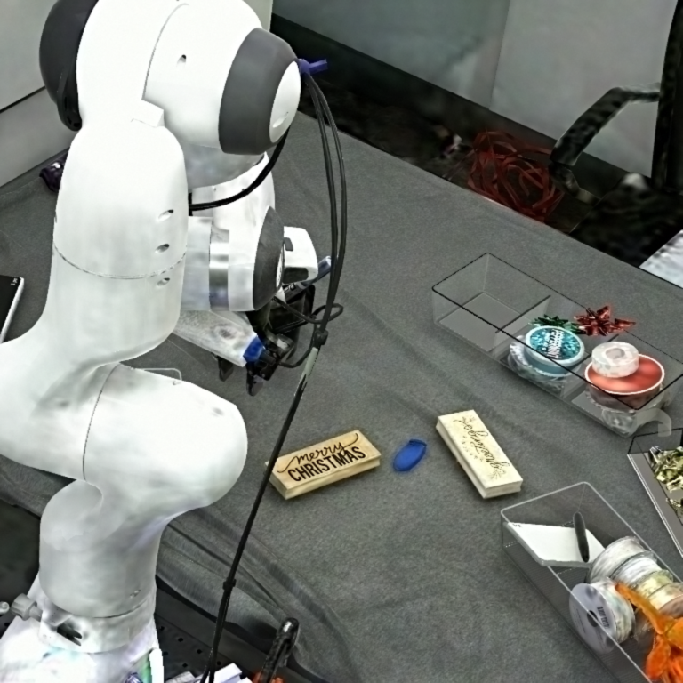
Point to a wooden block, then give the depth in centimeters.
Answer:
(302, 478), 217.3 centimeters

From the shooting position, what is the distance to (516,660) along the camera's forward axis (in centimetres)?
202.4

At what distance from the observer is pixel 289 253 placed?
2004mm

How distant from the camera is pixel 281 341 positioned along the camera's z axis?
2.07 m

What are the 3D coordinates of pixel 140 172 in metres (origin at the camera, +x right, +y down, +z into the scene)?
(-0.158, -0.133, 1.452)

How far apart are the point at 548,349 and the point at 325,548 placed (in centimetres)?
45.3

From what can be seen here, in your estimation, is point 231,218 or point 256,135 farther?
point 231,218

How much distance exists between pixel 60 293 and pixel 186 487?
0.21 m

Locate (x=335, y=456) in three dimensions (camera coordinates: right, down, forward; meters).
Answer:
(-0.007, 0.137, 2.210)

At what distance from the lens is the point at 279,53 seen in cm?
148.4

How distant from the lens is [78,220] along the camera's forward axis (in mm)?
1475

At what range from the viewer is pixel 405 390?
236.4 centimetres

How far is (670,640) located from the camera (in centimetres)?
196.1

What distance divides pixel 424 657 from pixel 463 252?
2.557ft

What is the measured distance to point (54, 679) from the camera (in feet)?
5.67

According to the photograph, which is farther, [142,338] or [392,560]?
[392,560]

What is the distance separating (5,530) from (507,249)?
0.90 m

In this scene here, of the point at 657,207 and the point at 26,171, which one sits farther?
the point at 657,207
